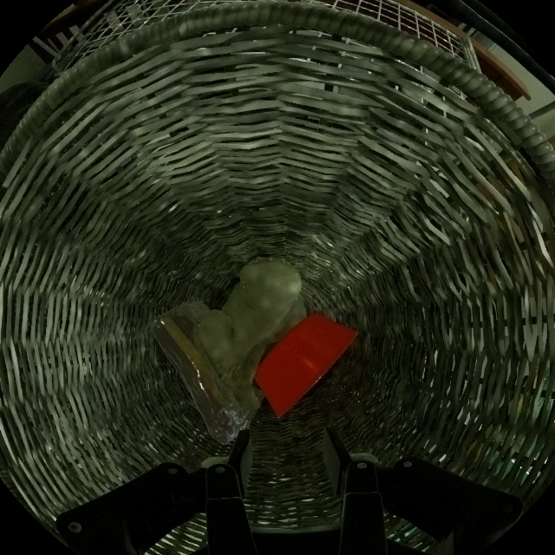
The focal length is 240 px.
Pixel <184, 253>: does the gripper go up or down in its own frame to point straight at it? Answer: up
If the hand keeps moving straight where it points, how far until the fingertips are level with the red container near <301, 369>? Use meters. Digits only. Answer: 0.061
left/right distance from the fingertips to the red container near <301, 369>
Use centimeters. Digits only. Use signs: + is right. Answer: 1.3
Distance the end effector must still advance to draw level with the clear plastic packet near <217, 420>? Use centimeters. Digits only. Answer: 7.8
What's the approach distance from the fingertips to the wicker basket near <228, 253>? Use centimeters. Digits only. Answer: 9.6
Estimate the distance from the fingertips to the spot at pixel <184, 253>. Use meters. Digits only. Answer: 0.159
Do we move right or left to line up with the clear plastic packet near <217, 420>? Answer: left
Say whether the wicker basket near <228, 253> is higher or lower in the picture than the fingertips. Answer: higher
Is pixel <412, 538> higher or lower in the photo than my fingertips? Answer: lower
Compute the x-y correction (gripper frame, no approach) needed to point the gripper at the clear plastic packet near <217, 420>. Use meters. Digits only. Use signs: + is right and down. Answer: (-0.061, 0.026)
